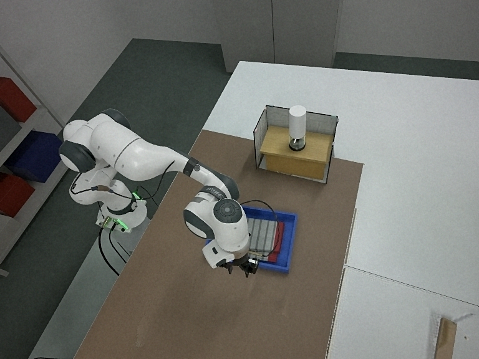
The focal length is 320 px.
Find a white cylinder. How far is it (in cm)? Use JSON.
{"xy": [294, 129], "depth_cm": 117.1}
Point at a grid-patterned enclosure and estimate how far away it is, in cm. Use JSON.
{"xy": [322, 129], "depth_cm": 129.3}
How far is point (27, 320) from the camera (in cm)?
189.5
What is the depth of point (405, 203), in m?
1.23
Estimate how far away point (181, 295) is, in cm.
114.8
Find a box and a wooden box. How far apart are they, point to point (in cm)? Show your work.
Box: pixel (286, 255), depth ≈ 117.5 cm
Wooden box: pixel (282, 162), depth ≈ 132.2 cm
Gap in the image plane ≈ 34.6 cm
Depth gap = 132.2 - 117.5 = 14.7 cm
Total distance = √(gap in the image plane² + depth gap²) = √(34.6² + 14.7²) = 37.6 cm
